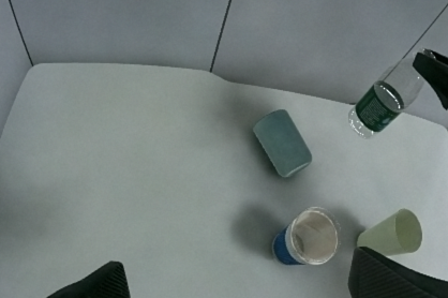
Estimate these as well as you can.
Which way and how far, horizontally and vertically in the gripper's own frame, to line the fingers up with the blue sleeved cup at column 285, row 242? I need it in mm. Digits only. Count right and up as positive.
81, -114

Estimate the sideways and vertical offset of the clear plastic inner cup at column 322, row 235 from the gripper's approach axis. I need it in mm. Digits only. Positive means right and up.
143, -115

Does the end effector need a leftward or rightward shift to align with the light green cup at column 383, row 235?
right

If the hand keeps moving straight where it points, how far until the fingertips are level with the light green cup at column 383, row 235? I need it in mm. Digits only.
266

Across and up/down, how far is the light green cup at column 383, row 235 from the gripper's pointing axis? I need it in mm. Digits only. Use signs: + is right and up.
255, -119

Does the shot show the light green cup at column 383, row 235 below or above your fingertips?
above

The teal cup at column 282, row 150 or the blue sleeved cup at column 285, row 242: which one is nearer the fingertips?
blue sleeved cup

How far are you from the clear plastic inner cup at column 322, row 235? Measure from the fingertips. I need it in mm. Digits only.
323

